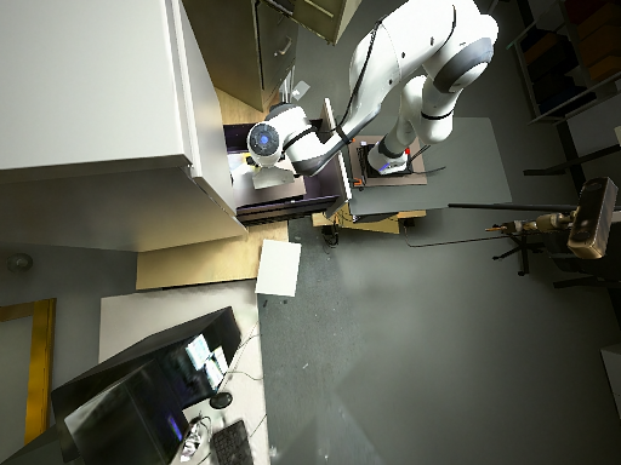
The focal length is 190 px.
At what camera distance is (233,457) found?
2.969ft

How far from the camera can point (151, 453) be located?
1.461 ft

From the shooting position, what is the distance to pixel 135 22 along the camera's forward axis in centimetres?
26.0

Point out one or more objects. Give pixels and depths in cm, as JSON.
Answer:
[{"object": "keyboard", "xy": [238, 445], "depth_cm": 91.5}, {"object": "mouse", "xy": [223, 399], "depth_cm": 91.6}]

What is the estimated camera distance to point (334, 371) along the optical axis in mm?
1704

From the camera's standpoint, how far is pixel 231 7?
24.24 inches

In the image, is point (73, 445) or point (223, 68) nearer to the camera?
point (73, 445)

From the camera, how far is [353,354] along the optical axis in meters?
1.754

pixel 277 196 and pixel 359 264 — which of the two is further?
pixel 359 264

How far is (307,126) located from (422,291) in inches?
81.68

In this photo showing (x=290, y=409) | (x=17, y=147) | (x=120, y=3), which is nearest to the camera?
(x=17, y=147)

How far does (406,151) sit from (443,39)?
23.95 inches

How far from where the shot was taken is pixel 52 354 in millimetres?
745

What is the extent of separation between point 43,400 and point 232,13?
1.475m

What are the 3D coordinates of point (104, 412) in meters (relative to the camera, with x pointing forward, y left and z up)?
(0.443, 0.478, -0.419)

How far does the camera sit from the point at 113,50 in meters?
0.250

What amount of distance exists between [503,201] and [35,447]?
225.3cm

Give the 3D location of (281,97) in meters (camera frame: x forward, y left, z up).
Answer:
(2.033, 0.304, 1.442)
